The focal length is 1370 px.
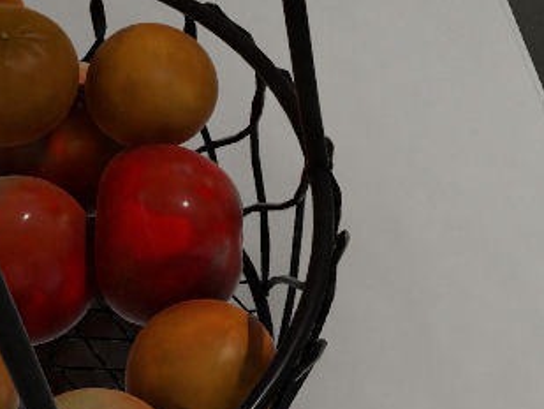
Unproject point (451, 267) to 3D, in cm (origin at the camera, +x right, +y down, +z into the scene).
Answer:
(7.6, 2.6, 57.7)

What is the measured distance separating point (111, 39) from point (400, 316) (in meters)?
0.16

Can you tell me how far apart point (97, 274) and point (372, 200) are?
0.488 ft

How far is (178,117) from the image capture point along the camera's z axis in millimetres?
510

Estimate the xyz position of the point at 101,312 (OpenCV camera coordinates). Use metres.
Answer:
(-0.069, 0.044, 0.565)

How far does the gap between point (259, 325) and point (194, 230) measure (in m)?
0.04

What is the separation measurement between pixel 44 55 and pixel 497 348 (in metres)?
0.21

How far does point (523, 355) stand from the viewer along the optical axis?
543mm

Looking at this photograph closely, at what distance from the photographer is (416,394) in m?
0.53

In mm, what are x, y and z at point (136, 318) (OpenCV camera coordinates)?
(-50, 42, 509)

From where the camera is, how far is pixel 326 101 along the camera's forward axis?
652mm

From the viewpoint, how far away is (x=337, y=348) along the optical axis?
21.58 inches

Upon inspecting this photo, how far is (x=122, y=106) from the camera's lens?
0.51 m

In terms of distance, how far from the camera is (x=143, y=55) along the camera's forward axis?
1.669ft

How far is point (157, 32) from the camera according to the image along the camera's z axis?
0.52 meters

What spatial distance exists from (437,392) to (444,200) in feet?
0.35

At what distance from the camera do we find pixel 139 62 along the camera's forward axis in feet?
1.66

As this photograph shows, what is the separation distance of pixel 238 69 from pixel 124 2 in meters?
0.08
